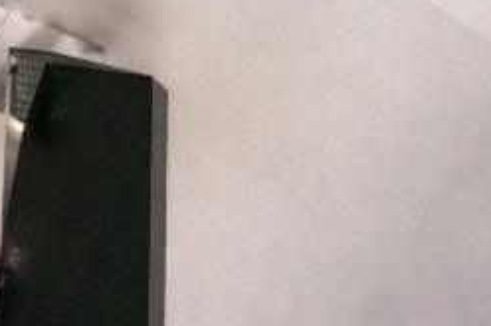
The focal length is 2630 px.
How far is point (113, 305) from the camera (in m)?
4.48
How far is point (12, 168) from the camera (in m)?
4.55
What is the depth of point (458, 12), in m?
4.70
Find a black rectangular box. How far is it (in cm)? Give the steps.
Location: (111, 200)
Opposite edges: (4, 186), (166, 197)
Apparent size = sqrt((166 - 4)^2 + (197 - 186)^2) = 162 px
Real size: about 28.2 cm
Depth = focal length * real size / apparent size = 2630 * 28.2 / 162 = 457.8 cm
